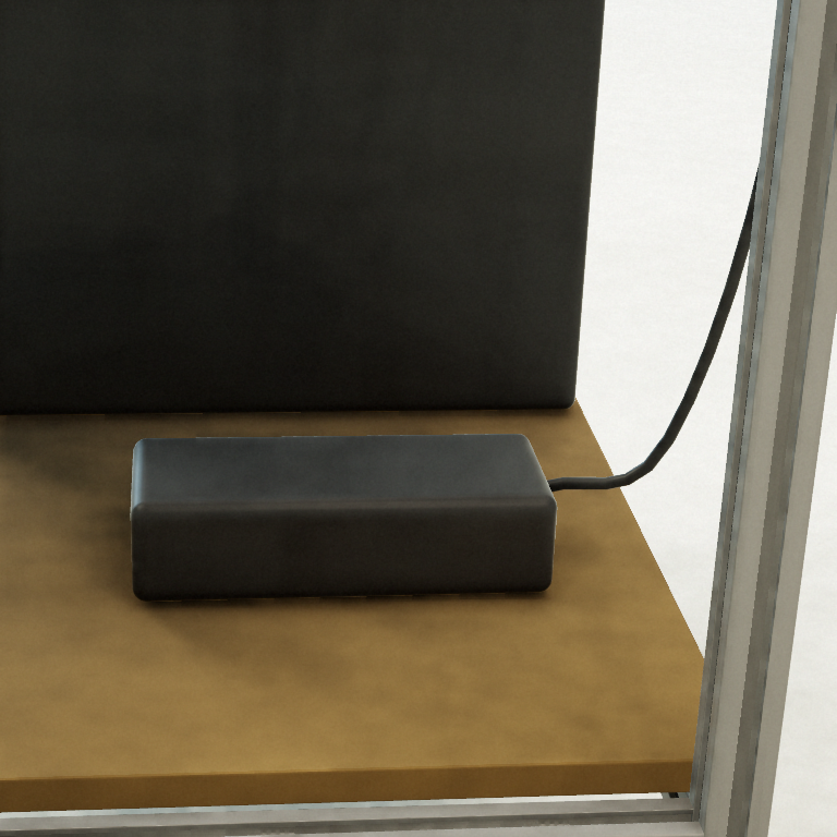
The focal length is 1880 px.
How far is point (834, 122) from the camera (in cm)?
45.3
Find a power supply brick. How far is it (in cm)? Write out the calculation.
Position in the image: (186, 494)
Opposite edges: (130, 520), (556, 514)
Apparent size = sqrt((556 - 130)**2 + (520 - 514)**2) = 426 px
Physical size ~ 13.9 cm
Depth = focal length * physical size / apparent size = 1880 * 13.9 / 426 = 61.3 cm
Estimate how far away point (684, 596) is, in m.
0.99
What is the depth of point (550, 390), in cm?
77.6
